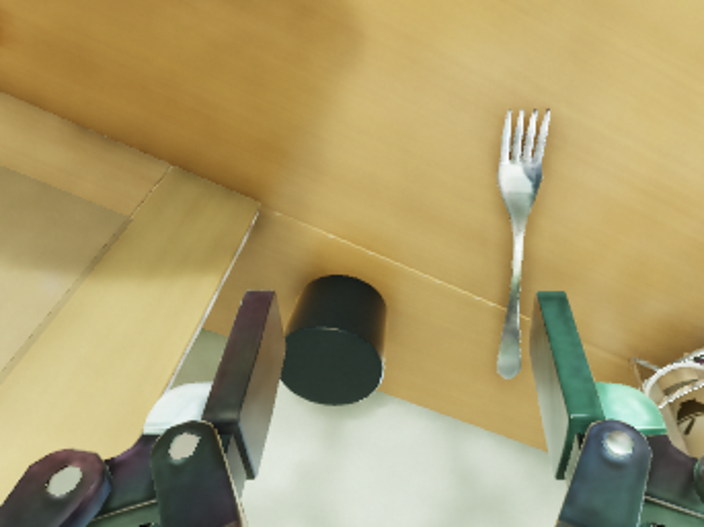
For the log: distance between the fork at (526, 173) and the black cylinder at (323, 343)? In centimetres, please. Roughly is fine. The 3D distance between the fork at (526, 173) and the black cylinder at (323, 343) comes to 13 centimetres.
Based on this photo, what's the distance between the surface at (522, 513) and the surface at (198, 464)? In centimetres, please. Roughly is fine. Taking depth into account, the surface at (522, 513) and the surface at (198, 464) are 33 centimetres apart.
How much distance separates the camera from the fork at (526, 173)? In centimetres, please. Roughly is fine. The fork at (526, 173) lies at roughly 27 centimetres from the camera.
Can you see whether the black cylinder at (323, 343) or the surface at (378, 482) is farther from the camera? Out of the black cylinder at (323, 343) and the surface at (378, 482), the one further from the camera is the surface at (378, 482).
From this vantage point, how far off is the surface at (23, 175)? In centimetres, please. Roughly is fine. The distance from the camera to the surface at (23, 175) comes out to 26 centimetres.
Report the point-to-point distance between the surface at (142, 396) and the surface at (674, 210). In centimetres, please. Roughly is fine. The segment joining the surface at (142, 396) and the surface at (674, 210) has a length of 25 centimetres.
does the surface at (142, 396) exceed 10 centimetres in distance from the camera yes
